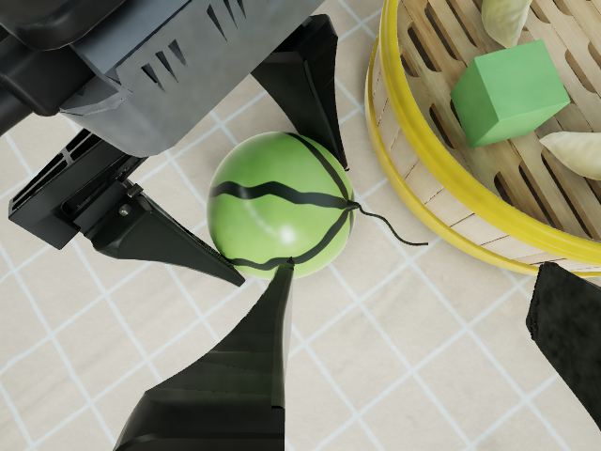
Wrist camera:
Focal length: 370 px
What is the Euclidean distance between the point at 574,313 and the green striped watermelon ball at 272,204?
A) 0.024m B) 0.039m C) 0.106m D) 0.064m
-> C) 0.106m
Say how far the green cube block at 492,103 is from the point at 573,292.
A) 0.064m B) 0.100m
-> B) 0.100m
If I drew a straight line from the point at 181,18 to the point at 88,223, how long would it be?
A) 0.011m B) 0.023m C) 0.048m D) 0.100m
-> D) 0.100m
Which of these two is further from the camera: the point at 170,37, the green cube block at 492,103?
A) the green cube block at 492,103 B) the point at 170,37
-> A) the green cube block at 492,103
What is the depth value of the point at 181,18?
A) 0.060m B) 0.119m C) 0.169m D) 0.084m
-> A) 0.060m
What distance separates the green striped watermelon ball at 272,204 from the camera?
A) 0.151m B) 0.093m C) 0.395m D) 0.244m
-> A) 0.151m
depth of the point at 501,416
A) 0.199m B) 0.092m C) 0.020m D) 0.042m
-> A) 0.199m
